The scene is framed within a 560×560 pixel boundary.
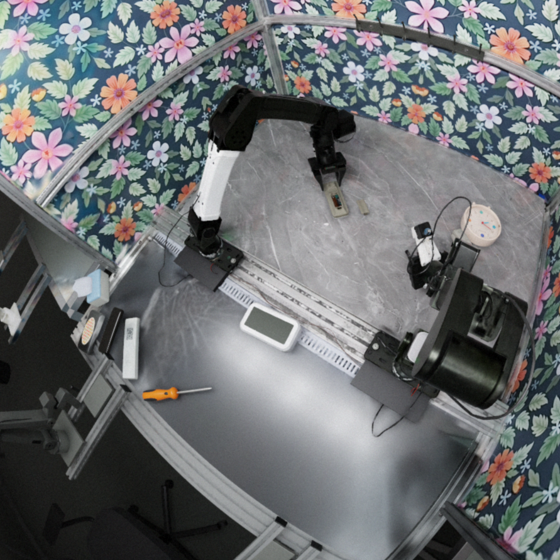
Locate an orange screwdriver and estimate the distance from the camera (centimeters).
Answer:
[166, 393], 65.3 centimeters

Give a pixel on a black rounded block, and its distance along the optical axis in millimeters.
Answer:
(110, 335), 772 millimeters

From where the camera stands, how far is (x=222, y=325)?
731 mm

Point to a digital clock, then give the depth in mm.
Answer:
[258, 326], 659 mm

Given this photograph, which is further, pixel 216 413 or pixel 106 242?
pixel 106 242

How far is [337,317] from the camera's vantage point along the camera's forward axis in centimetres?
68.3

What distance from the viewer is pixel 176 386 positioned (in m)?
0.687

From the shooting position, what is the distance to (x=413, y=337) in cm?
49.3

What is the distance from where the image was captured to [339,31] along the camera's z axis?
0.692m

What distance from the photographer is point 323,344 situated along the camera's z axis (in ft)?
2.167

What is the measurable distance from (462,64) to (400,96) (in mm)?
281

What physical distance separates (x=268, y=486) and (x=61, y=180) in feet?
3.045

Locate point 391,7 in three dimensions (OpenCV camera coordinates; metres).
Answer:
(0.328, -0.793, 0.513)

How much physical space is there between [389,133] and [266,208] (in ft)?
1.782

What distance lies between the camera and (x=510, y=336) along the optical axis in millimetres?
215

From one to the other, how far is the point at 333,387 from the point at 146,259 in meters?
0.694

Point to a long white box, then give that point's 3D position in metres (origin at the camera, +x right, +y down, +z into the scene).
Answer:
(129,346), at (-0.441, 0.197, 0.741)

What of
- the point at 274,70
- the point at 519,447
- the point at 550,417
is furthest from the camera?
the point at 274,70

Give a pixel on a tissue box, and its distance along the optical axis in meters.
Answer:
(97, 284), 0.812 meters

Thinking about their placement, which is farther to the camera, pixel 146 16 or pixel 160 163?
pixel 160 163

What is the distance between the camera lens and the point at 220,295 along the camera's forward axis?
2.514 feet

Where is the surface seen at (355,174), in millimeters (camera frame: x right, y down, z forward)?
(241, -336, 846)

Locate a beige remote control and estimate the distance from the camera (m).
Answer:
(329,188), 0.815 m
